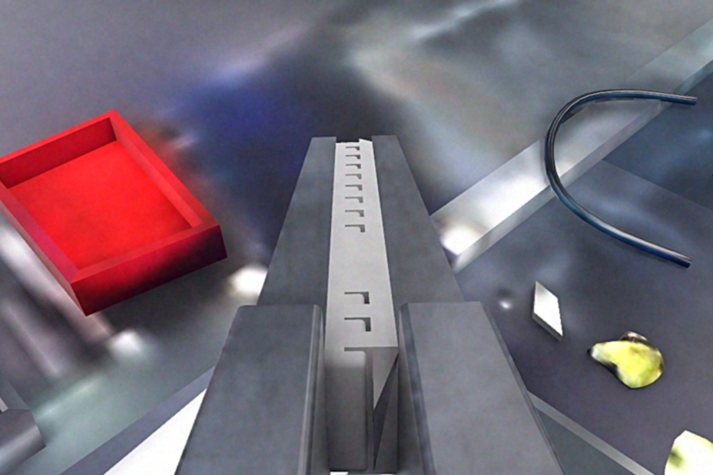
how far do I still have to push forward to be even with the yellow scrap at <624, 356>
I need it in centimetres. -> 22.6
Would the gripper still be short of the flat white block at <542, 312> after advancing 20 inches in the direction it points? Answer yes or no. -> No
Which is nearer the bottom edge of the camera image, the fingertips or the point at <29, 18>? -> The fingertips
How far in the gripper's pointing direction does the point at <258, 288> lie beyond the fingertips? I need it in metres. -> 0.285
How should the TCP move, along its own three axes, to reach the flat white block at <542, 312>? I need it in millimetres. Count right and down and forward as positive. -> 125, 177, 259
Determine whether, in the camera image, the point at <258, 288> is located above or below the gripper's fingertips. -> Below
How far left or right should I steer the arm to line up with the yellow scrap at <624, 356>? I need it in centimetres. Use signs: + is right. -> 16.5
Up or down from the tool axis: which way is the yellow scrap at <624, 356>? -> down
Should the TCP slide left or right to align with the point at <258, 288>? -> left
